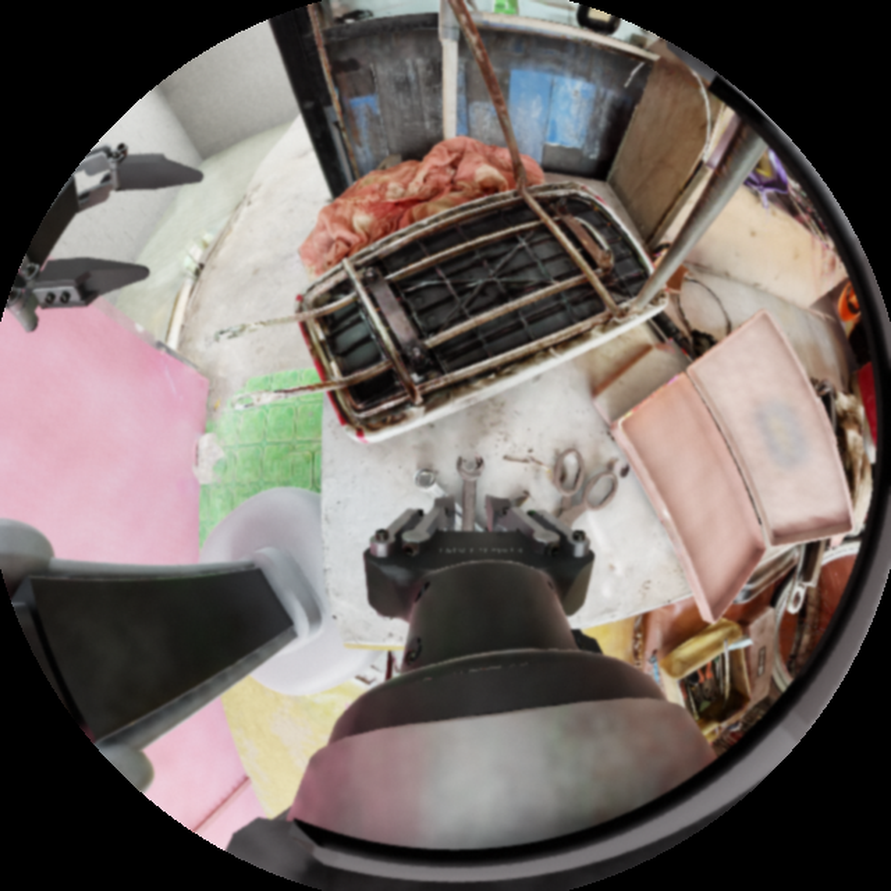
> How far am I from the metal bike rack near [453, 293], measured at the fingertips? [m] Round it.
Approximately 0.16 metres.
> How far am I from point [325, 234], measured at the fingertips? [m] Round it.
Approximately 0.33 metres.
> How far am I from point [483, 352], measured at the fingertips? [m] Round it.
Approximately 0.11 metres.
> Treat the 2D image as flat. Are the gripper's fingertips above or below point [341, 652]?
Above.
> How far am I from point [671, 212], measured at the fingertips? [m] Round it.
Approximately 0.42 metres.
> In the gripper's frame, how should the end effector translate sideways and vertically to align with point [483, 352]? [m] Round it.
Right: 0.01 metres and up: 0.11 metres.
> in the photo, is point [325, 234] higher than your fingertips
Yes.
